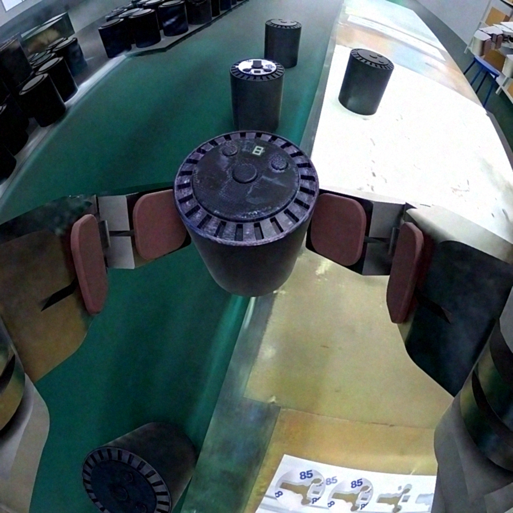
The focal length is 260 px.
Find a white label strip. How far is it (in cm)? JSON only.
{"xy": [416, 495], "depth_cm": 13.8}
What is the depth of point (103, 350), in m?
0.204
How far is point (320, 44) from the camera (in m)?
0.437
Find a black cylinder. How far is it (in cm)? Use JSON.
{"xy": [246, 175], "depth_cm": 10.0}
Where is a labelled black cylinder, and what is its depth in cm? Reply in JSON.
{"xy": [249, 91], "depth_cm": 24.1}
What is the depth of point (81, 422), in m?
0.175
